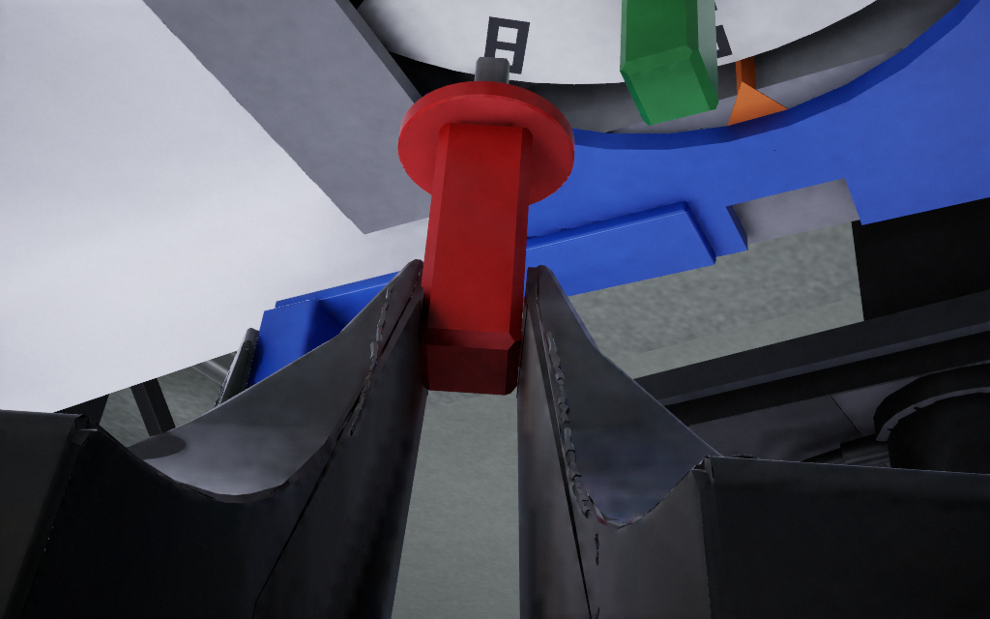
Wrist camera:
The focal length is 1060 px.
How much more forward travel do the fingers need to be level with the green peg at [687, 62], in cm?
4.0
Tell me if the green peg at [687, 62] is further right than the fingers. Yes or no?
Yes.
